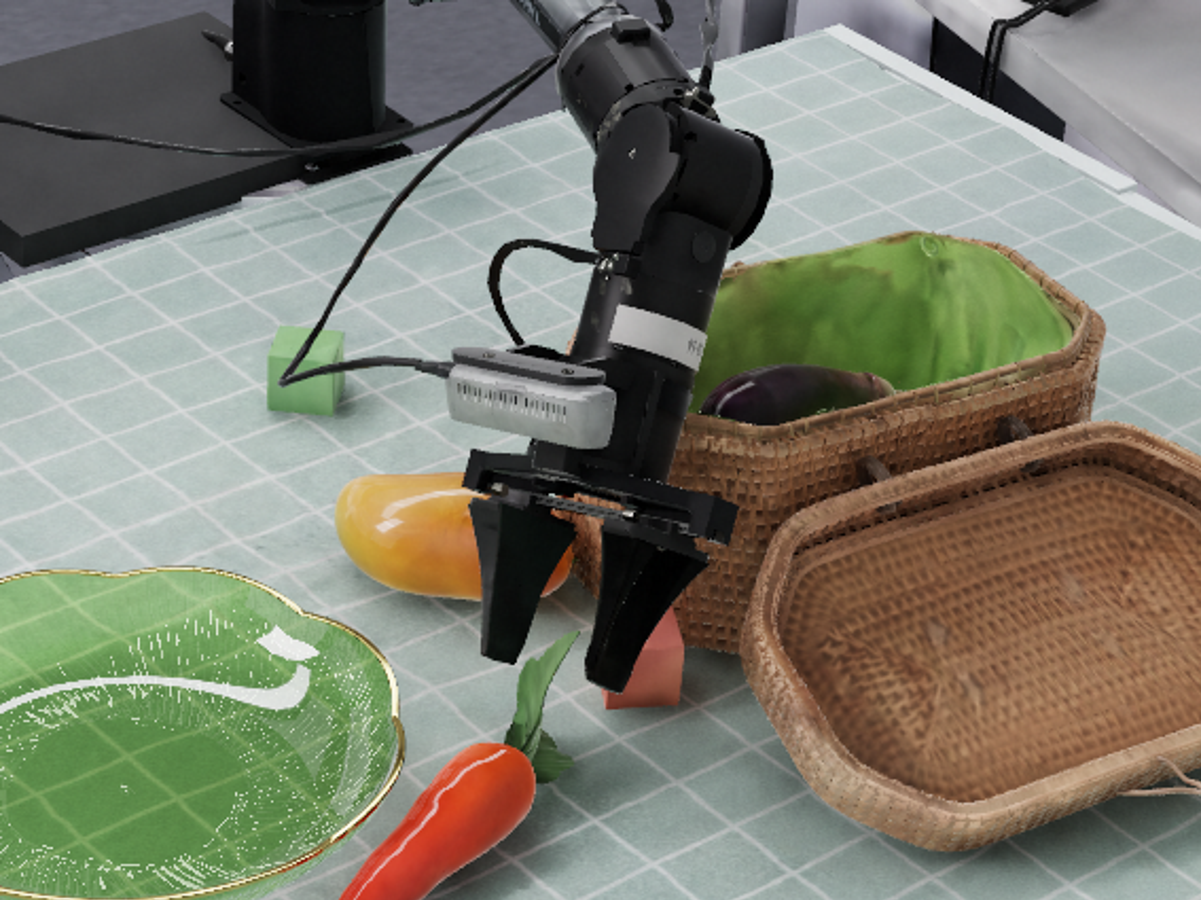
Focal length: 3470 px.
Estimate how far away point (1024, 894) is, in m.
1.519
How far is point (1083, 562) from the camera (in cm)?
163.4
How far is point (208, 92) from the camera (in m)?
2.101
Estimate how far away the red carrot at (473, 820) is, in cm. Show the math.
True size ~ 3.9 cm
Edge pixels: (429, 785), (499, 842)
Size in the image = sqrt((499 - 429)**2 + (842 - 785)**2) = 90 px
Distance from the camera = focal length * true size / size in the image = 3470 * 3.9 / 90 = 150.4 cm
